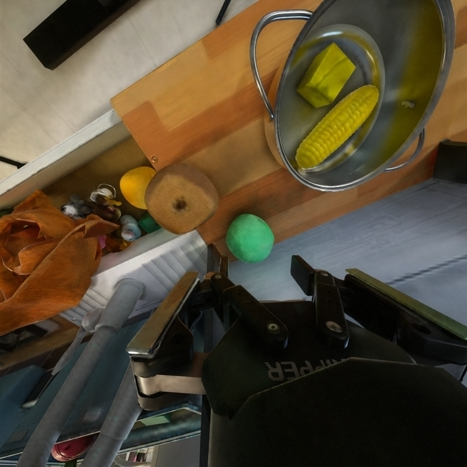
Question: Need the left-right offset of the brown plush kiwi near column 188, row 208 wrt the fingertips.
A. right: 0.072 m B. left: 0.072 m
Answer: B. left: 0.072 m

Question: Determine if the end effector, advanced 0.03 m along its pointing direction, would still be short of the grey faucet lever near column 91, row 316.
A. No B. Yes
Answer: B. Yes

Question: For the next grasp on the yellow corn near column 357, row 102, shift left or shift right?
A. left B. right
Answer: B. right

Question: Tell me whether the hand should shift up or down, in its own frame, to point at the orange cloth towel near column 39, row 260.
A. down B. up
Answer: A. down

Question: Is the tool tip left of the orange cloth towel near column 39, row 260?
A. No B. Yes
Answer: A. No

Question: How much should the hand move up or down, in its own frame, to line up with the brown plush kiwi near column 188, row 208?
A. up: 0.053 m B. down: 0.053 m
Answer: A. up: 0.053 m

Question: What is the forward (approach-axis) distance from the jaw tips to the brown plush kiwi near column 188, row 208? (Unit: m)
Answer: 0.012 m.

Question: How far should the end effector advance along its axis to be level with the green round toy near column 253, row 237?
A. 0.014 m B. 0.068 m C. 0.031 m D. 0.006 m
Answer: C. 0.031 m

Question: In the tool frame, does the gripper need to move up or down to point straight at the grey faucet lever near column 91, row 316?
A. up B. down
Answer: B. down

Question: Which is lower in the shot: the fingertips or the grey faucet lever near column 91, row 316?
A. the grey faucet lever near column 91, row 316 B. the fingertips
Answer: A. the grey faucet lever near column 91, row 316

